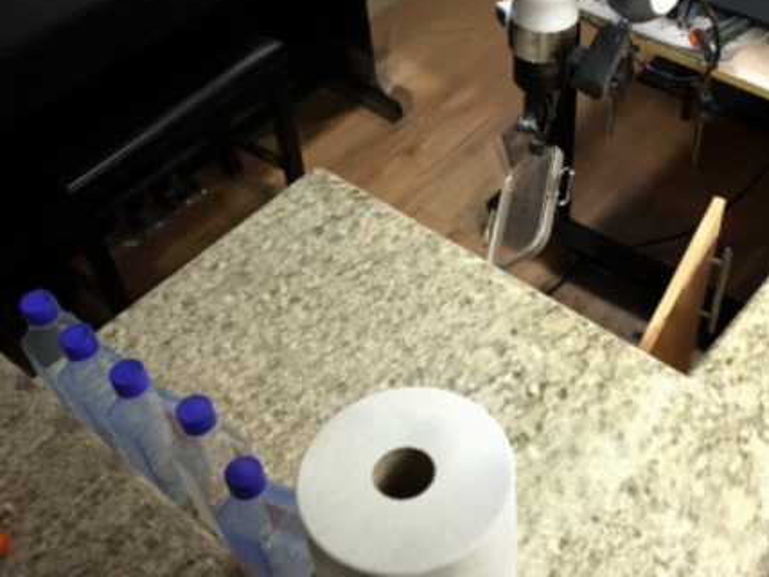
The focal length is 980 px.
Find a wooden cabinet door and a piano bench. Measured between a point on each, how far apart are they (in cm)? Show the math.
Wooden cabinet door: pixel (658, 340), depth: about 131.5 cm
Piano bench: pixel (105, 123), depth: about 194.0 cm
Gap across the image: about 106.0 cm
Depth gap = 194.0 - 131.5 = 62.5 cm
Total distance = sqrt(gap across the image^2 + depth gap^2) = sqrt(106.0^2 + 62.5^2) = 123.1 cm
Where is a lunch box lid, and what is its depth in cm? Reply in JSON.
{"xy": [543, 189], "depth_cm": 135.1}
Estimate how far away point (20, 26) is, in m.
1.73
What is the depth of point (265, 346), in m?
1.09
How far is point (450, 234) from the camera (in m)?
2.40
